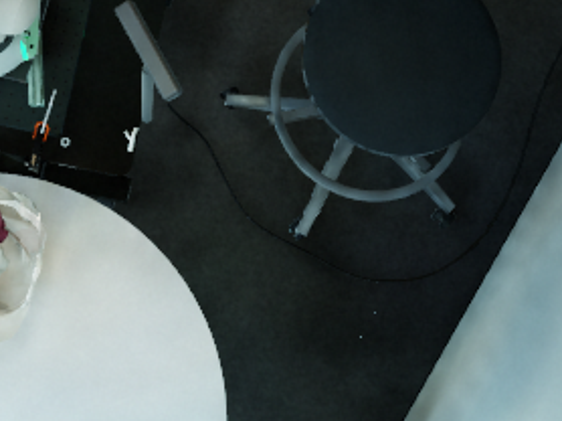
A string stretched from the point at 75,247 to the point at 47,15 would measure 0.48 m.
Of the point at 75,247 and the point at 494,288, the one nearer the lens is the point at 75,247.
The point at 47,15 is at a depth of 2.25 m.
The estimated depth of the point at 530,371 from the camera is 2.31 m.
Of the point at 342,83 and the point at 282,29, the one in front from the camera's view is the point at 342,83.
